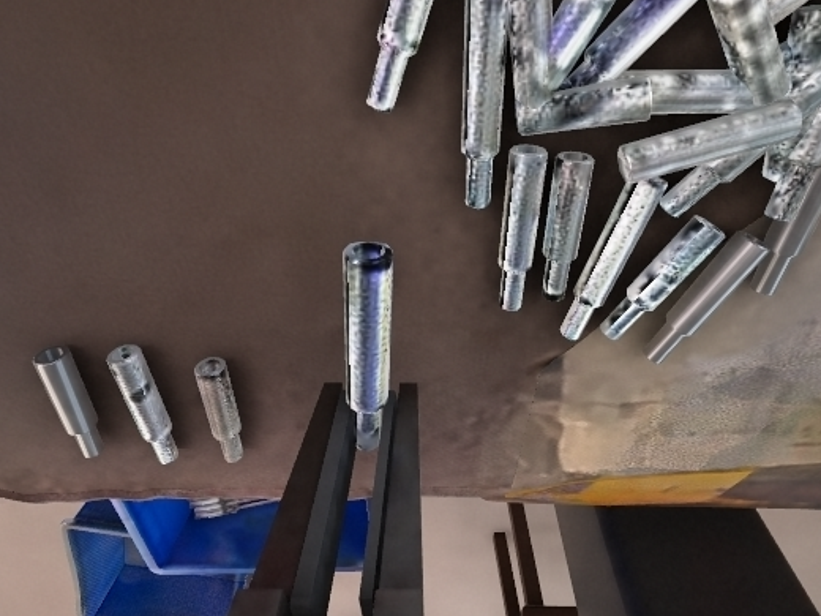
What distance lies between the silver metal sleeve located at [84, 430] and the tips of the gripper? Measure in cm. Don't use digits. Eleven centimetres.
